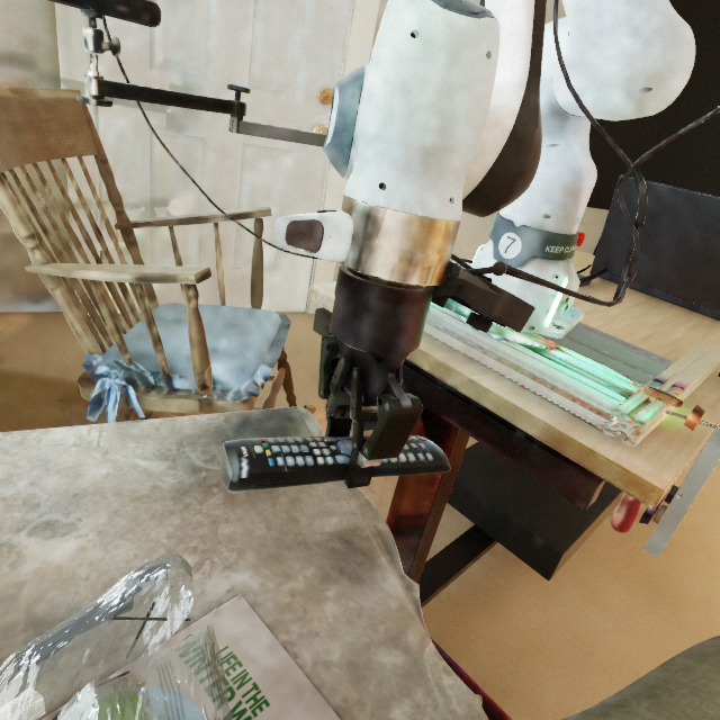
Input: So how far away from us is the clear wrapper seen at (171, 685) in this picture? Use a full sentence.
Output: The depth at the clear wrapper seen at (171, 685) is 15 in.
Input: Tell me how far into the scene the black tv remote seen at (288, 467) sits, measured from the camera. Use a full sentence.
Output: From the viewpoint of this photo, the black tv remote seen at (288, 467) is 16 in away.
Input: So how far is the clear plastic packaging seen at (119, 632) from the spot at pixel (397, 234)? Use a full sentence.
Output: The distance separating the clear plastic packaging seen at (119, 632) and the spot at pixel (397, 234) is roughly 15 in.
